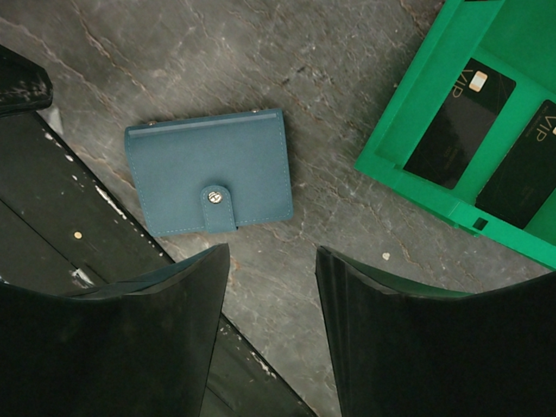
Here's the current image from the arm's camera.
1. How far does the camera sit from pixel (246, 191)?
18.4 cm
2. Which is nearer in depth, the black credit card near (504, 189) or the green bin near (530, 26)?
the green bin
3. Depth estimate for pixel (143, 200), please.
18.2 cm
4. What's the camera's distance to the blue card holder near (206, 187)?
17.5 cm
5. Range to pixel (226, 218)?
18.7 cm
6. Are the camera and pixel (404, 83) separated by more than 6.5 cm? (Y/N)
Y
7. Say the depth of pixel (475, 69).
18.4 cm
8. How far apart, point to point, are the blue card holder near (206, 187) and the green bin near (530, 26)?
20.8 cm
